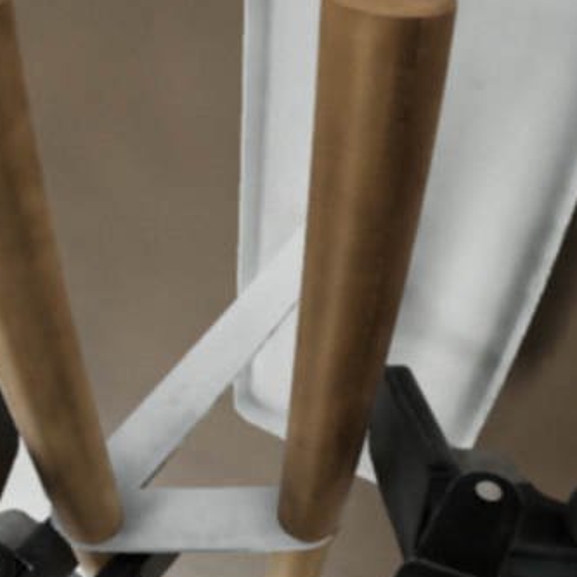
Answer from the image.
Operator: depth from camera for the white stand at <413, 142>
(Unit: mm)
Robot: 72 millimeters
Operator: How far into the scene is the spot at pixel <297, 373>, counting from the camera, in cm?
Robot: 10.8 centimeters
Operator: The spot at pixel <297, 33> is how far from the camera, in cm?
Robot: 19.1 centimeters
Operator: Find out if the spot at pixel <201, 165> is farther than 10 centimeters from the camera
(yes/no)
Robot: yes
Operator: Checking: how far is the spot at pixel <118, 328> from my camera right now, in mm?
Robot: 449 millimeters
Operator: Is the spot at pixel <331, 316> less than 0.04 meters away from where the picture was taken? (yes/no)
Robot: no
